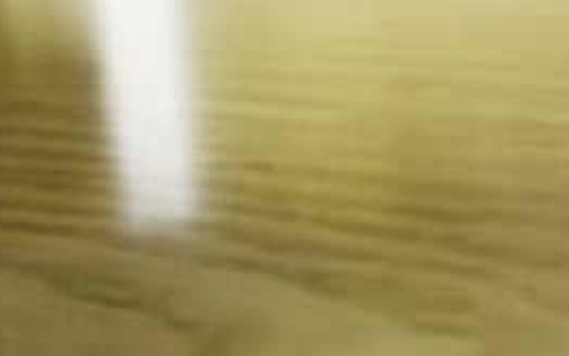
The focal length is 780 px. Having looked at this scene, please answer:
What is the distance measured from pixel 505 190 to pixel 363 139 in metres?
0.03

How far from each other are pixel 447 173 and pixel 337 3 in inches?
1.81

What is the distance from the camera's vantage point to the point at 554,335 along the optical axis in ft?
0.60

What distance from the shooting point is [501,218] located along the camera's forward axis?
0.18 m

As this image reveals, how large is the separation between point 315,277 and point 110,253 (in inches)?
1.88

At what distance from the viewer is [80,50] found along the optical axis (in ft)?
0.58

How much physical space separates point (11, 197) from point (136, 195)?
0.03m

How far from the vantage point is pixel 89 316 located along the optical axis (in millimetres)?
182

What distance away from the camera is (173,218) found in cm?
18.0

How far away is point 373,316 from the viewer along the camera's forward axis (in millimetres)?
182

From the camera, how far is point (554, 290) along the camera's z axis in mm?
182

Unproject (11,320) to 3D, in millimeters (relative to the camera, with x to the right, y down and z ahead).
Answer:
(-65, 34, 181)

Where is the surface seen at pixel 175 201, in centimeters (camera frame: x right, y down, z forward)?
(-2.5, 0.6, 18.0)

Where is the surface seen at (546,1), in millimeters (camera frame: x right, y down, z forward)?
(58, -40, 178)

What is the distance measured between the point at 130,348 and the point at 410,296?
6.6 cm

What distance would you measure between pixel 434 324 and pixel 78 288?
82mm

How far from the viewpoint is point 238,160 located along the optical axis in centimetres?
17.9

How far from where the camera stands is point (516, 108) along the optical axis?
7.05 inches
